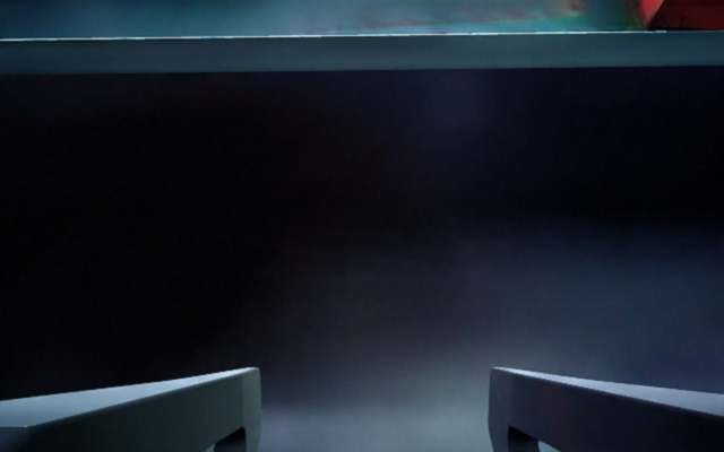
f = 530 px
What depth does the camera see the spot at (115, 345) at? 1015 millimetres
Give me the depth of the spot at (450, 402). 966 millimetres
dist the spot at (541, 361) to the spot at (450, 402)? 193 millimetres
